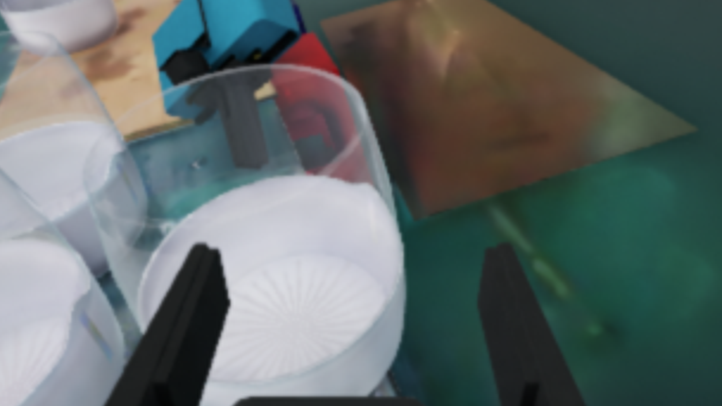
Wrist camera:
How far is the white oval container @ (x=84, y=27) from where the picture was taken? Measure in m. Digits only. 0.771
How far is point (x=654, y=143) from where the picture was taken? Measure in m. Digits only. 1.599
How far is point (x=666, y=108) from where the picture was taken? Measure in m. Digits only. 1.742
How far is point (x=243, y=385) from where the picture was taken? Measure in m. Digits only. 0.257
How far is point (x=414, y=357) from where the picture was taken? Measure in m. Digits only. 1.168
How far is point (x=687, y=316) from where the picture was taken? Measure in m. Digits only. 1.153
